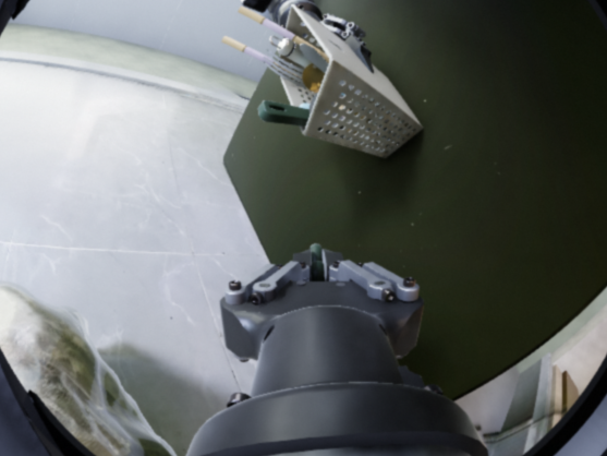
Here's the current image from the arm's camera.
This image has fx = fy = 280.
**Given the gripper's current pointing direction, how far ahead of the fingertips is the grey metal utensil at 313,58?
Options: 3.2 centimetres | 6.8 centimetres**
3.2 centimetres

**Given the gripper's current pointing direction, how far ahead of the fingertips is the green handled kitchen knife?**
0.5 centimetres

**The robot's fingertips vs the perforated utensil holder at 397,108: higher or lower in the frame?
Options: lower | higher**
lower

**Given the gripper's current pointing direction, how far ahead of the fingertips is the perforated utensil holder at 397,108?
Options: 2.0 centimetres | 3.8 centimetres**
3.8 centimetres

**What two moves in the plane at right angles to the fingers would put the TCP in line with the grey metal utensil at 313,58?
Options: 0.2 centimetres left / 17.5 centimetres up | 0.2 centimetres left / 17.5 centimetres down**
0.2 centimetres left / 17.5 centimetres up

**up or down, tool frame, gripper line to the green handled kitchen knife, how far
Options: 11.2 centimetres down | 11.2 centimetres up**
11.2 centimetres up

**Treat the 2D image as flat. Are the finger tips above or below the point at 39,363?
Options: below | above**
above

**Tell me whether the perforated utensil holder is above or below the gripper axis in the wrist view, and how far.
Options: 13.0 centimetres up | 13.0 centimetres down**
13.0 centimetres up

